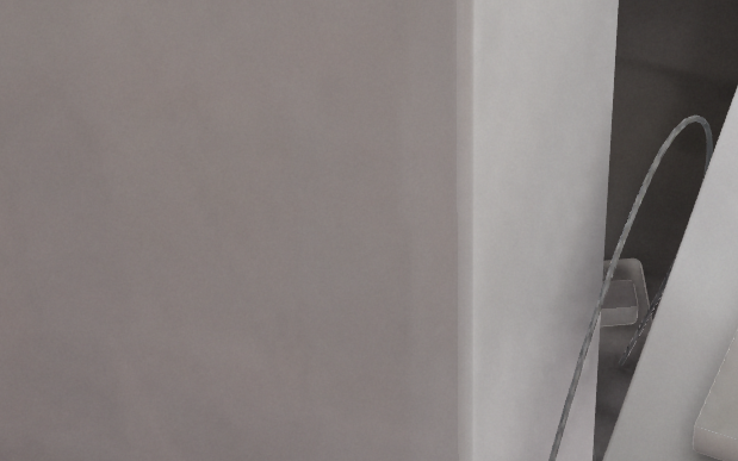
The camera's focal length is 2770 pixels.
> How far back from the lens is point column 107, row 101? No need to be exact.
102 centimetres
> How far back from the lens is point column 7, row 138? No need to be exact.
105 centimetres
> How far back from the lens is point column 291, row 186? No need to be exact.
103 centimetres
> How far back from the lens is point column 438, row 63? No need to be exact.
96 centimetres
